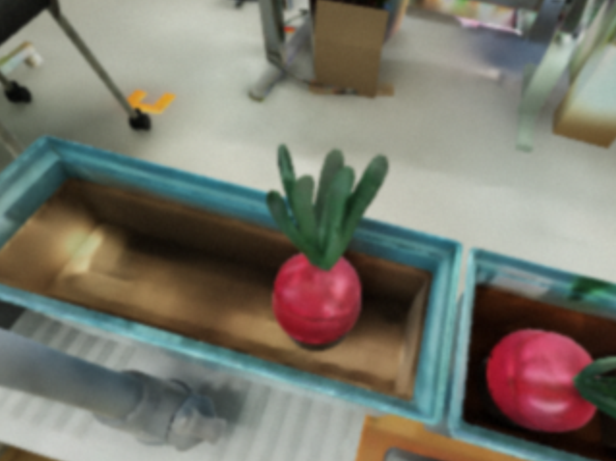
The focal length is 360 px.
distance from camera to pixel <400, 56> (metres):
1.621
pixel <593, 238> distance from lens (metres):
1.017
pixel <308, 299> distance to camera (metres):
0.181
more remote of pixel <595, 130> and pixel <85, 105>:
pixel <85, 105>
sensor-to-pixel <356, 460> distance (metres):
0.271
